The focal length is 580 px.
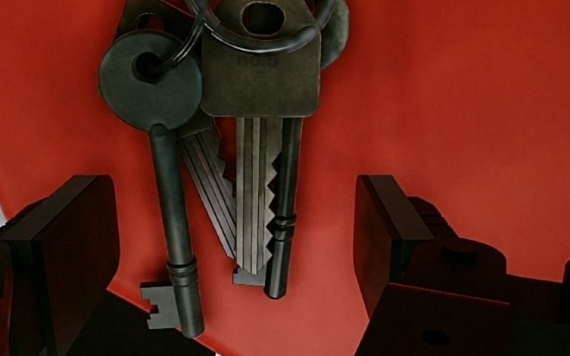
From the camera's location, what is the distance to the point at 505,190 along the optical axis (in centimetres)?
13.8

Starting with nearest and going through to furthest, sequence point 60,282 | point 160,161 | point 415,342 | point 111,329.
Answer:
point 415,342
point 60,282
point 160,161
point 111,329

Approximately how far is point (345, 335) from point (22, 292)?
0.09 m

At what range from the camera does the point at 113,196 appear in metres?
0.12

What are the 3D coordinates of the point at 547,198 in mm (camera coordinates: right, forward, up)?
(62, 138, -5)

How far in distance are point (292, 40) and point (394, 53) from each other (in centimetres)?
2.7

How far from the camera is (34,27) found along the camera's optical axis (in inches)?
4.91

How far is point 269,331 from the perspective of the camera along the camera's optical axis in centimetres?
14.8

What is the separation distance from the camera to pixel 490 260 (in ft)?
0.25

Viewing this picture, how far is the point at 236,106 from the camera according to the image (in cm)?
11.9

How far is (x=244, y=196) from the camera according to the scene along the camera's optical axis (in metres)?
0.13

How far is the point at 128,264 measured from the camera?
142mm

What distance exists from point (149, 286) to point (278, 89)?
0.187ft

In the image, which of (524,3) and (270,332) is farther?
(270,332)

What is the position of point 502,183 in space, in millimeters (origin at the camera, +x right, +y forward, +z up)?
(51, 137, -1)

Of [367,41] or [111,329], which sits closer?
[367,41]

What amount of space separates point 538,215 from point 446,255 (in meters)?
0.07
